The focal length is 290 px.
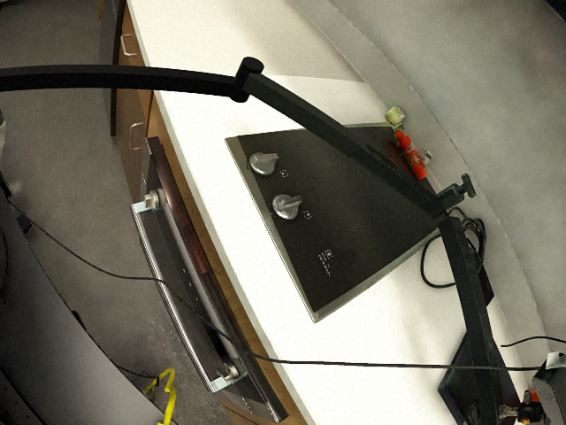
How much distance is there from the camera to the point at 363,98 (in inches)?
28.75

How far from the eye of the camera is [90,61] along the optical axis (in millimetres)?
1418

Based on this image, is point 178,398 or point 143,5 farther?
point 178,398

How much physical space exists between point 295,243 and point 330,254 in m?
0.059

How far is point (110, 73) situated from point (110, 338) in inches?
40.07

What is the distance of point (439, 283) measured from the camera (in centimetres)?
52.5

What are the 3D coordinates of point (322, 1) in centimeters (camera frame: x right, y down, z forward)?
(13.5, -72.3, 80.8)

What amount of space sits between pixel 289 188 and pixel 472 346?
1.136 feet

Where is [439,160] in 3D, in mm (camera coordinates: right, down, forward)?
(415, -138, 688)

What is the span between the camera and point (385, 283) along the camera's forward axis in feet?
1.501

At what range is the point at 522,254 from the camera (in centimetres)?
56.1

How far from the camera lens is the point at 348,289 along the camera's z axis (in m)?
0.413

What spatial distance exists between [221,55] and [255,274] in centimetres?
46.4

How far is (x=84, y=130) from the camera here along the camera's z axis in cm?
122.2

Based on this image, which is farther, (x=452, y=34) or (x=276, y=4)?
(x=276, y=4)

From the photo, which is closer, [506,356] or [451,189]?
[451,189]

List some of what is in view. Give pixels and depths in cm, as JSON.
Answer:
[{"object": "pale green roll", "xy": [395, 116], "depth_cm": 70.6}, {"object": "hob knob", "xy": [287, 205], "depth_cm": 41.0}, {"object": "oven knob", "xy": [226, 369], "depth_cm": 46.3}]

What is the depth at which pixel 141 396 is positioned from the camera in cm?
33.2
